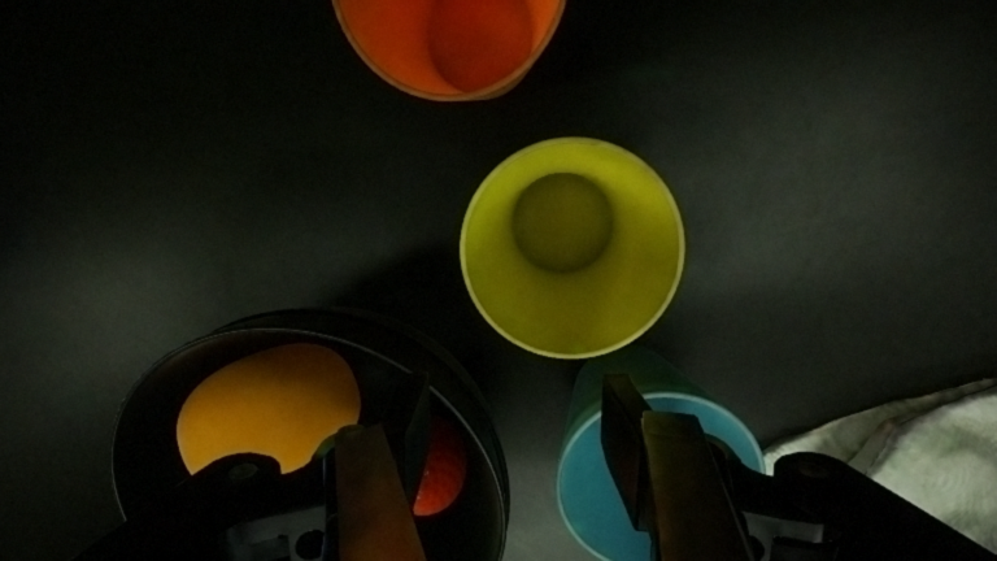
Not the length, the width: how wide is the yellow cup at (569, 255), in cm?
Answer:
7.8 cm.
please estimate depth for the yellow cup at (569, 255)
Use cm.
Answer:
25.3 cm.
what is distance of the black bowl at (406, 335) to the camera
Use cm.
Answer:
20.5 cm.
